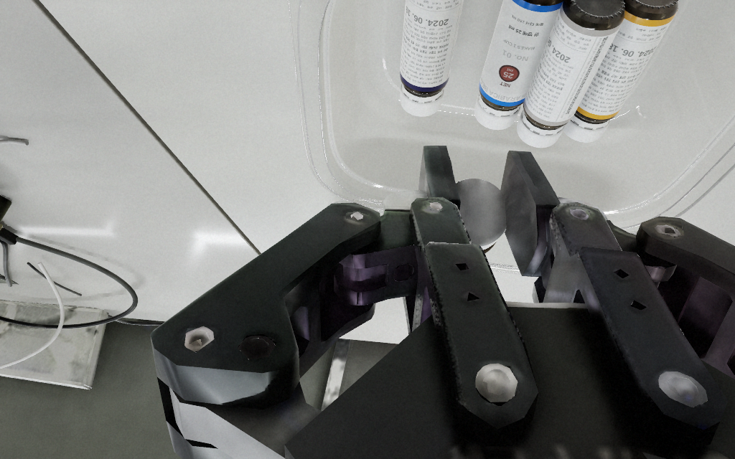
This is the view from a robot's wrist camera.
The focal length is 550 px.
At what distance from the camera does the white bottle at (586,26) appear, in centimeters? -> 20.7 centimeters
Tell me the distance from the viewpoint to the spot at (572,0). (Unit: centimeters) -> 20.9 centimeters
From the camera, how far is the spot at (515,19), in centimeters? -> 22.1 centimeters
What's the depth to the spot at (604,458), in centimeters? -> 7.4 centimeters
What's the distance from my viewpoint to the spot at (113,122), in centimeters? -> 38.7 centimeters
